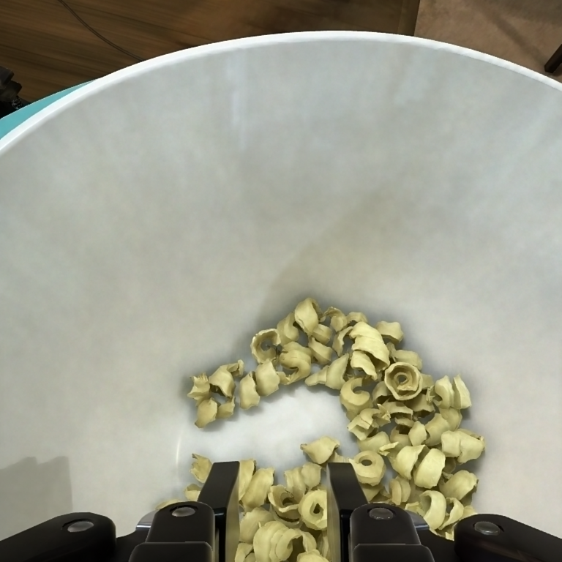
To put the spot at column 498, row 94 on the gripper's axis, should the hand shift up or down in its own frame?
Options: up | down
up
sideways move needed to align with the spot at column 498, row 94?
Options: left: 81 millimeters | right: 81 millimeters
right: 81 millimeters
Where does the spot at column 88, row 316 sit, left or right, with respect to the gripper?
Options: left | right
left
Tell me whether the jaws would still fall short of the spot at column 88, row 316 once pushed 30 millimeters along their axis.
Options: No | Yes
Yes
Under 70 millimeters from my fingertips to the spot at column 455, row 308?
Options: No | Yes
No
